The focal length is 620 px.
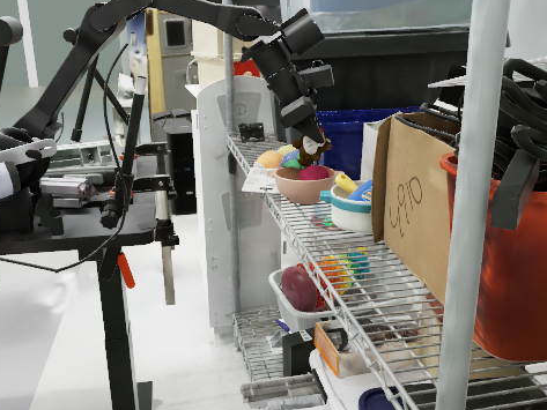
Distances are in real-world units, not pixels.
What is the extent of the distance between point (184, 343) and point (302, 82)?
126.4cm

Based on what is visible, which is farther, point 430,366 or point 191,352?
point 191,352

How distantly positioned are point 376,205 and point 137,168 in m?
0.572

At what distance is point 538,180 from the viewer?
58.1 cm

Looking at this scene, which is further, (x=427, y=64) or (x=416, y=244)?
(x=427, y=64)

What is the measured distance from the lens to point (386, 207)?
0.964 meters

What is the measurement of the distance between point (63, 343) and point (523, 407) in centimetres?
151.8

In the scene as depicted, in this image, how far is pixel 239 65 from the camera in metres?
1.887

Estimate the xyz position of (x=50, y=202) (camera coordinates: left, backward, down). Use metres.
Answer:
(0.340, -0.941, -0.004)

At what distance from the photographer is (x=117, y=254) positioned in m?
1.120

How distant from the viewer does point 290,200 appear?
1.191 metres

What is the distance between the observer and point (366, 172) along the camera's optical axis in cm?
124.6

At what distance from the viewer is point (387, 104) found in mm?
1438

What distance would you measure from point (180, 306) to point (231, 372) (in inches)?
19.22

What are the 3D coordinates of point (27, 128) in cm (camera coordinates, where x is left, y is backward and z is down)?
(45.0, -112.8, -13.9)

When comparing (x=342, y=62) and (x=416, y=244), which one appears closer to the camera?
(x=416, y=244)

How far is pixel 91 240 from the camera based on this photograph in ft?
3.116

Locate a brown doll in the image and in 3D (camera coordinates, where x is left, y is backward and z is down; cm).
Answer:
(311, 154), at (-7.1, -115.1, -9.5)
